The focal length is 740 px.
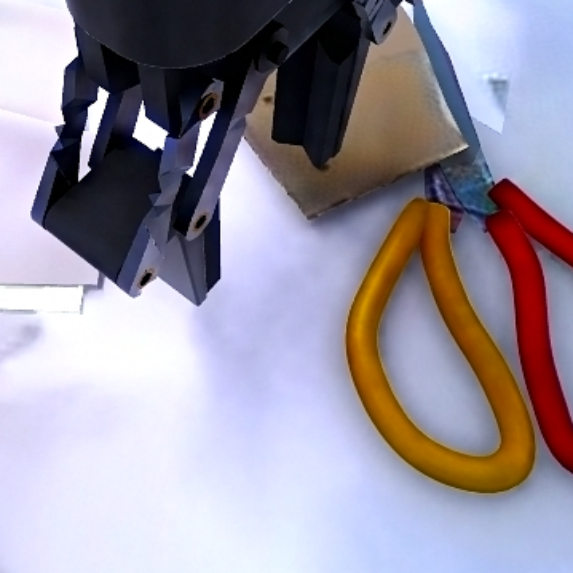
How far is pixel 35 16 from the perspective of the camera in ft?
1.057

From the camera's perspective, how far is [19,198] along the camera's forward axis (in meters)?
0.280

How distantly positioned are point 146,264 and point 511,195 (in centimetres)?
17.5

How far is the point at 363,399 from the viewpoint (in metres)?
0.255

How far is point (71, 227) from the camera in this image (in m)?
0.170

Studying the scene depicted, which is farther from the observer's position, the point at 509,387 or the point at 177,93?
the point at 509,387

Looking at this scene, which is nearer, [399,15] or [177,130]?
[177,130]

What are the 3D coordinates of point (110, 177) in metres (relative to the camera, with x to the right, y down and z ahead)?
(-0.043, -0.026, 0.175)

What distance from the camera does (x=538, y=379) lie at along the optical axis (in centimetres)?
26.0

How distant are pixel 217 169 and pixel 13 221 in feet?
0.459

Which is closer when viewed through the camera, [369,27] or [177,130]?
[177,130]

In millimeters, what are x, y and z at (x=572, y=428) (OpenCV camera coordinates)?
(92, 46, 254)

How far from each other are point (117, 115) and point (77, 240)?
0.032 meters

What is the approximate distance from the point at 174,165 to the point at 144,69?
0.069 ft

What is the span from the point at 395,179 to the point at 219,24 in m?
0.180

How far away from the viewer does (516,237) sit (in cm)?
28.3

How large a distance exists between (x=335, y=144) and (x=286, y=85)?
31 millimetres

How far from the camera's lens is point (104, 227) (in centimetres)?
16.9

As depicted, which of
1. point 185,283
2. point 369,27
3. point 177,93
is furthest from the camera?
point 185,283

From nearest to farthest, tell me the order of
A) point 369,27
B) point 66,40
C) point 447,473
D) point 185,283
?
point 369,27
point 185,283
point 447,473
point 66,40

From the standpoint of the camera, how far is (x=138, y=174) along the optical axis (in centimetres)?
17.6

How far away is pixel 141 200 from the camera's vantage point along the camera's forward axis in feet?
0.569

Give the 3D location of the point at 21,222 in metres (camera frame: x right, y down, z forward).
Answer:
(-0.102, -0.025, 0.276)
